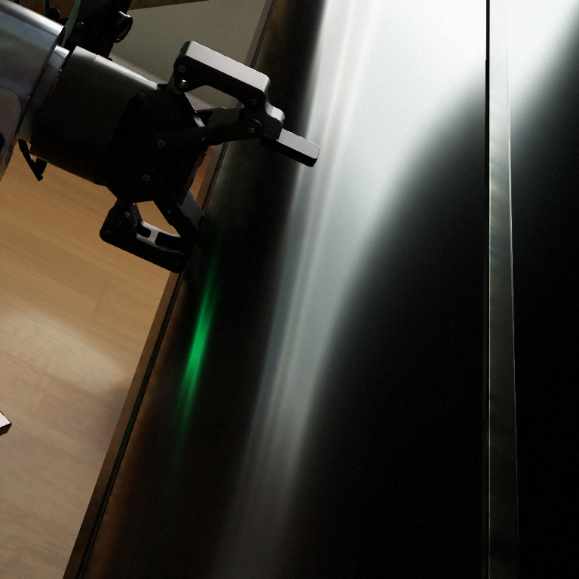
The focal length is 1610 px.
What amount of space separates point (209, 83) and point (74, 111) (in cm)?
8.4

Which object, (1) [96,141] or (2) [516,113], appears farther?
(2) [516,113]

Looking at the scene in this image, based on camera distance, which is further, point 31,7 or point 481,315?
point 31,7

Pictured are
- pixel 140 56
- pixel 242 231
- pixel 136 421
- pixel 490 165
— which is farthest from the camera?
pixel 140 56

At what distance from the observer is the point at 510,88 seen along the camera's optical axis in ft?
4.699

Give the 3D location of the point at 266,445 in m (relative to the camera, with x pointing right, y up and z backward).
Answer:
(-0.011, -0.076, -0.780)

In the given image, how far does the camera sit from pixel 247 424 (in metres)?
0.790

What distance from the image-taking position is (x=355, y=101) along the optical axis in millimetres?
1154

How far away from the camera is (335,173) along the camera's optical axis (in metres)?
1.048

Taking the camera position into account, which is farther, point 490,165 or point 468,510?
point 490,165

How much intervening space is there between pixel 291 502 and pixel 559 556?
0.207 meters

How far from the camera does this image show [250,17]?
9.078 feet

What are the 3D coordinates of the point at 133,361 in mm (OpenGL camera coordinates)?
(-220, -102, -2274)

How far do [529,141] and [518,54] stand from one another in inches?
7.31

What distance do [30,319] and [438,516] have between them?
148.3cm

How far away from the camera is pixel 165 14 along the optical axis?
2780 millimetres

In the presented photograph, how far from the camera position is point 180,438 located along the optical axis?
78.3cm

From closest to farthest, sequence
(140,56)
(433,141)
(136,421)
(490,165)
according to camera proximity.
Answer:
(136,421) < (433,141) < (490,165) < (140,56)

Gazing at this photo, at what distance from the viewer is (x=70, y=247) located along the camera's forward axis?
2421 mm

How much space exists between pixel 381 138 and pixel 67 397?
1.100 meters

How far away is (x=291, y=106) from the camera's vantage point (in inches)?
44.29

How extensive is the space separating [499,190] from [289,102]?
0.200 m

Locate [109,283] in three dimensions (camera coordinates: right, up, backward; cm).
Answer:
(-26.7, 0.8, -239.7)
